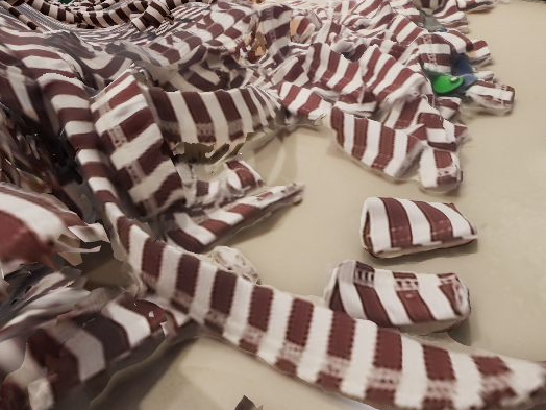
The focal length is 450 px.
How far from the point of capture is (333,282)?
116mm

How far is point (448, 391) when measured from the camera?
91 mm

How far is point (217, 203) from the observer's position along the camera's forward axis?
0.528 ft

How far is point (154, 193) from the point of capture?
14.6 cm

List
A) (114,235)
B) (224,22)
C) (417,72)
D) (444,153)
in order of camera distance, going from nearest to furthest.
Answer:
(114,235) < (444,153) < (417,72) < (224,22)

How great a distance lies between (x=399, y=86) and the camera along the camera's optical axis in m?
0.180

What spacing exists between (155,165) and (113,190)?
0.61 inches

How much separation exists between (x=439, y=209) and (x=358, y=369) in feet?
0.194

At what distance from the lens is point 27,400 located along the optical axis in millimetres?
107

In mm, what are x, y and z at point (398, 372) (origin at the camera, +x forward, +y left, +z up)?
(96, -27, -36)

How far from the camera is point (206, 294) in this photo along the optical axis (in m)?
0.117

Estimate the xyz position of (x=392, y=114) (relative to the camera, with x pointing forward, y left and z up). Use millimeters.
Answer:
(182, -48, 37)

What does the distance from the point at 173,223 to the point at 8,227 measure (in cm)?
9.3

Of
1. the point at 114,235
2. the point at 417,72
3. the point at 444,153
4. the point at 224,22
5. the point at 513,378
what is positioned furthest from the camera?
the point at 224,22

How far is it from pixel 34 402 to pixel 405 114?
153mm

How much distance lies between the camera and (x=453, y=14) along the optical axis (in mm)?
265

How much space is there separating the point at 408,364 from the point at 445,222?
1.88 inches

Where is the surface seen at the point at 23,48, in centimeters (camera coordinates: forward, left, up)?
(16.2, 8.9, 5.6)

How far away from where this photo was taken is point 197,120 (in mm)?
154

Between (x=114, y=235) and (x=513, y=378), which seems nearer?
(x=513, y=378)

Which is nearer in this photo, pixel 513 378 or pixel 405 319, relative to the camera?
pixel 513 378

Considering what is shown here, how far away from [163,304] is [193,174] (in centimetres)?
7.2

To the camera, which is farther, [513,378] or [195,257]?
[195,257]
